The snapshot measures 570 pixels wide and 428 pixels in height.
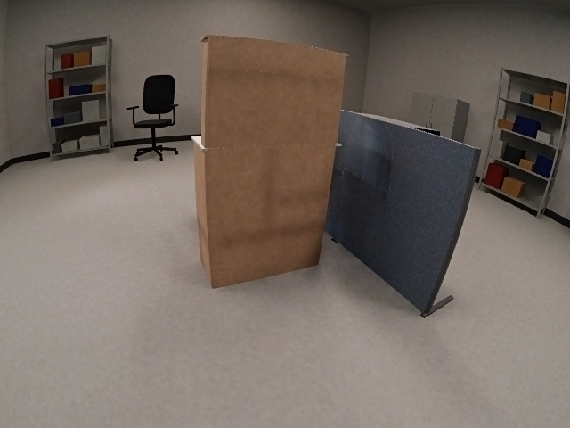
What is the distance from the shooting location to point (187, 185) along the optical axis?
2565mm

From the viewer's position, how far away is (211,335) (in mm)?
1050

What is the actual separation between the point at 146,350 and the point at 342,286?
0.981 meters

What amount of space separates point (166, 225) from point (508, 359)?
7.149ft

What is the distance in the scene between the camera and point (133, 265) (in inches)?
55.12

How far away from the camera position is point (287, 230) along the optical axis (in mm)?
1370

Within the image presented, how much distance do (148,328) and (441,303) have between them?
140.8 centimetres

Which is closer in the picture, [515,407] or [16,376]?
[16,376]

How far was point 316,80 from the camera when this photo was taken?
110.8cm

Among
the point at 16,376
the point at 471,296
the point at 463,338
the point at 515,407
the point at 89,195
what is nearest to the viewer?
the point at 16,376

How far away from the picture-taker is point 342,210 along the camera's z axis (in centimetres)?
170.7

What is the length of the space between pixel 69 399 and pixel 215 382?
0.561 meters

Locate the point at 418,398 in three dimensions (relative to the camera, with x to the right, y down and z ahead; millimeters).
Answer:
(488, 674, 803)

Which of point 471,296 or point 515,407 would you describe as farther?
point 471,296

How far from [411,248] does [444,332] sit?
0.443 metres

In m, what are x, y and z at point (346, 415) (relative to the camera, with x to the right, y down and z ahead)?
(0.203, 0.670, 0.762)

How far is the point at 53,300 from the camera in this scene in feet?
3.396

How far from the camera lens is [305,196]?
4.377 feet

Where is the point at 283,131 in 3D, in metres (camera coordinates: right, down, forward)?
(-0.006, -0.343, 1.144)

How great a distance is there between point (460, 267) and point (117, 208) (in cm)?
259.9

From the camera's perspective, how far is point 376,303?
129.5 cm

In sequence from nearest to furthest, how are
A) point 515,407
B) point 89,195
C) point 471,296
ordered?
point 515,407 < point 471,296 < point 89,195

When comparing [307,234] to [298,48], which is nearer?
[298,48]
